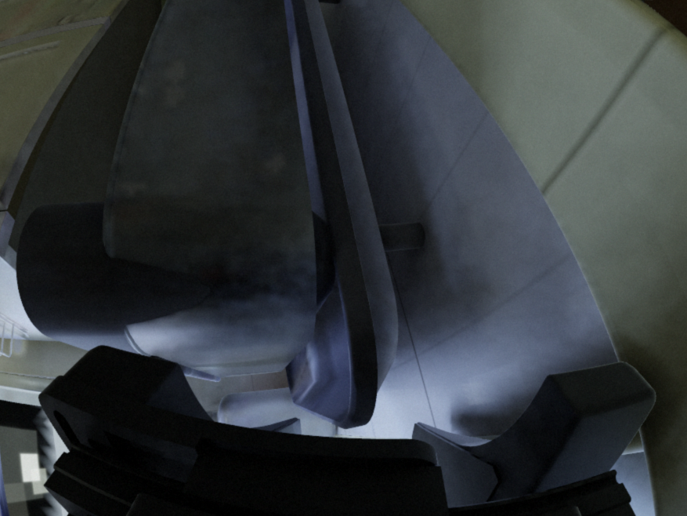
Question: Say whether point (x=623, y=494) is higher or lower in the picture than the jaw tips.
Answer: In the picture, point (x=623, y=494) appears lower than the jaw tips.

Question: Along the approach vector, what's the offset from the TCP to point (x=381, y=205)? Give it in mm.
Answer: 90 millimetres ahead.

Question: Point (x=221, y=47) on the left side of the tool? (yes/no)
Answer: yes

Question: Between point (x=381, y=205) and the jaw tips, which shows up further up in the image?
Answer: Point (x=381, y=205) is further up in the image.

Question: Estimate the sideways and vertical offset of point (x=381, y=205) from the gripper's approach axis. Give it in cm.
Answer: Go 1.1 centimetres to the right and 8.2 centimetres up.

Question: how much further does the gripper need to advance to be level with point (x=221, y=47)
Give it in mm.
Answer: About 39 millimetres, forward only.

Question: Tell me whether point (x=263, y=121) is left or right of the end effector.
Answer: Left, I think.

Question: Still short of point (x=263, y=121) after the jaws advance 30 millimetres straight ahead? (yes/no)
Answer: no

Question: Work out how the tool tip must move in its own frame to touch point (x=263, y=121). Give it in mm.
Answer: The TCP reaches point (x=263, y=121) after a tool-frame translation of 35 millimetres to the left, 131 millimetres up and 15 millimetres forward.

